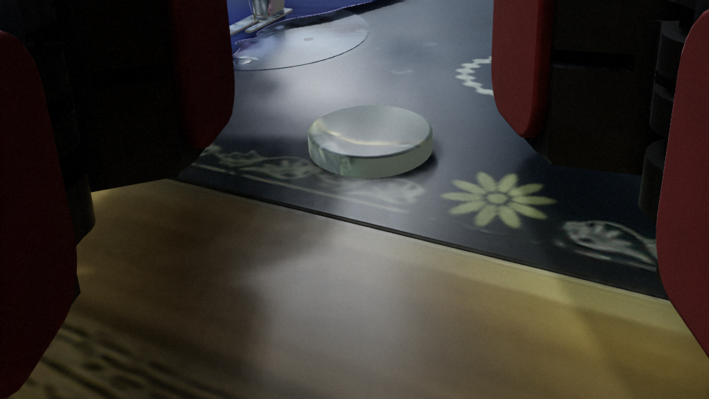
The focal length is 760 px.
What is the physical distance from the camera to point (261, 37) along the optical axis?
24.4 centimetres

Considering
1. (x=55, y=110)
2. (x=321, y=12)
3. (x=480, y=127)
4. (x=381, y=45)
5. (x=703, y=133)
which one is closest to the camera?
(x=703, y=133)

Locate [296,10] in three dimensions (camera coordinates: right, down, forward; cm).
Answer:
(-2.0, -6.5, 26.0)

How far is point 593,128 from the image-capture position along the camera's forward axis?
5.00 inches

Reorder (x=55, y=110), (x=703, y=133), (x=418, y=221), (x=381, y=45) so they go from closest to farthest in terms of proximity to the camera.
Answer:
(x=703, y=133) < (x=55, y=110) < (x=418, y=221) < (x=381, y=45)

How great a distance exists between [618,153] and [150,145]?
0.080m

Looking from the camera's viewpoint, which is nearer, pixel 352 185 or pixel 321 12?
pixel 352 185

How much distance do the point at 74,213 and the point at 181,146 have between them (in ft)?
0.083

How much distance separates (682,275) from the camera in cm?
8.4

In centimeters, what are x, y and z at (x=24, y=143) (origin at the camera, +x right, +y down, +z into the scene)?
(-3.5, -0.6, 8.0)

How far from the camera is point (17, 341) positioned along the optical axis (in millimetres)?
77

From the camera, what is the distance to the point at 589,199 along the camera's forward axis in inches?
5.88

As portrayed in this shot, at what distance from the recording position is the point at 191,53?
130 mm

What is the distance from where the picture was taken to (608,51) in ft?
0.397

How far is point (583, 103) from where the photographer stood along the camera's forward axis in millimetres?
126

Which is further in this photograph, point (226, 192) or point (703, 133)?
point (226, 192)

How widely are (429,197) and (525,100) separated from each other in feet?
0.096

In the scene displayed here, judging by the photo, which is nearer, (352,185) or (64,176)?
(64,176)

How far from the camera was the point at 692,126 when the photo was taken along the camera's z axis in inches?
3.15

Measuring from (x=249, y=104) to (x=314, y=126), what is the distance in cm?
3.3

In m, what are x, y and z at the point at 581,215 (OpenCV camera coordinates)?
(0.044, 0.003, 0.145)

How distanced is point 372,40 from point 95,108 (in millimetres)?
129

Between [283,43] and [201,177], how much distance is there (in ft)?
0.287
